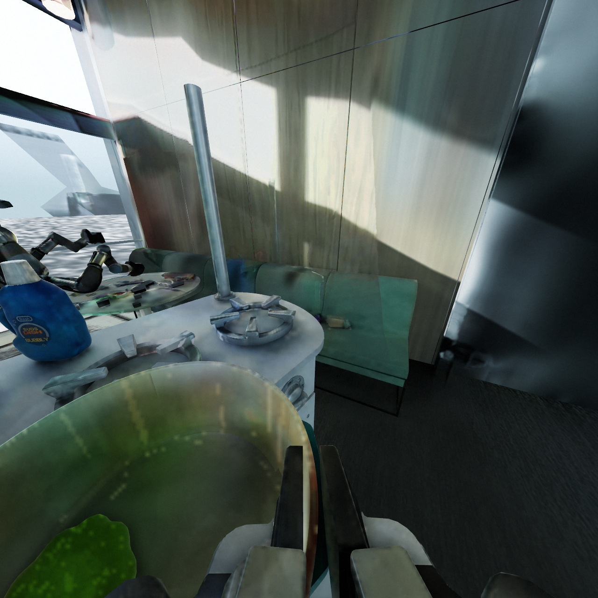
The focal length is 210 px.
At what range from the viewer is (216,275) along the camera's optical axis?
0.435 meters

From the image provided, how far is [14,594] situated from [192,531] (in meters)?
0.056

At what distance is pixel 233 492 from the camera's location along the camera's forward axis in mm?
116

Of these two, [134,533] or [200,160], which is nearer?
[134,533]

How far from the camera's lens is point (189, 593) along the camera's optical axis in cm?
8.5

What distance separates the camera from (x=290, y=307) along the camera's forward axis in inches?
16.43

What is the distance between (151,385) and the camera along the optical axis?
12.0 centimetres

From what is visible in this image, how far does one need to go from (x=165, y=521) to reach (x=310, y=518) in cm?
9.1

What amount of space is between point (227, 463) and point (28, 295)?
0.993 ft

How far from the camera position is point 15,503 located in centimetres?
8.3

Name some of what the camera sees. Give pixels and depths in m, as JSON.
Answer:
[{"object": "blue bottle", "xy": [46, 315], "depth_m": 0.245}]

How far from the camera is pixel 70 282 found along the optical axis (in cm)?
114.0

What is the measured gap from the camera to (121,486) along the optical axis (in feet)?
0.381

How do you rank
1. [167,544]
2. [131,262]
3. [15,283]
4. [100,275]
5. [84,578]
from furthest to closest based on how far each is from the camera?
[131,262], [100,275], [15,283], [167,544], [84,578]

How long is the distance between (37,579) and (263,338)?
0.239 metres

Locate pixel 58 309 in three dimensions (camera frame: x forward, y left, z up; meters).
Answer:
(0.254, 0.295, -0.012)

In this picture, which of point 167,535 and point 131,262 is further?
point 131,262

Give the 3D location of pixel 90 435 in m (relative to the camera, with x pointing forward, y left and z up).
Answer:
(0.106, 0.106, -0.070)
